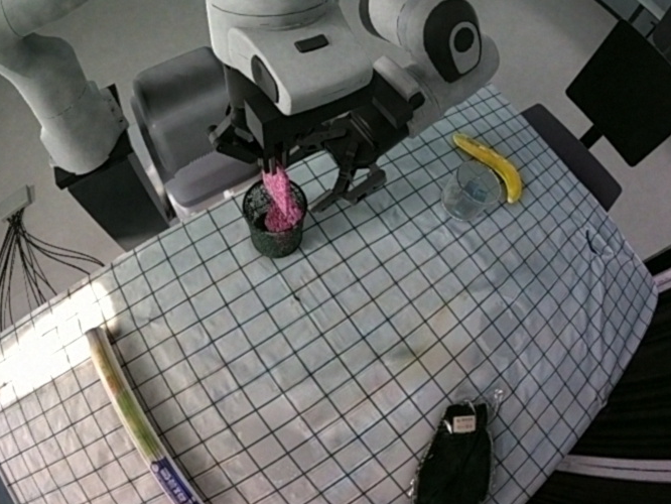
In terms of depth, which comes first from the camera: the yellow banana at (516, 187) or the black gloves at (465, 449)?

the black gloves

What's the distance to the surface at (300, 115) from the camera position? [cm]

around 21.4 cm

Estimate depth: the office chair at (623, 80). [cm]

around 85.3 cm

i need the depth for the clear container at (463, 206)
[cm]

around 57.3 cm

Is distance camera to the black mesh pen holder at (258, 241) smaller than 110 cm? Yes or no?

yes

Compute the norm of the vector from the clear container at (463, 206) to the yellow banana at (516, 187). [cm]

around 16.0 cm

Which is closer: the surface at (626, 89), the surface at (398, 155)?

the surface at (398, 155)

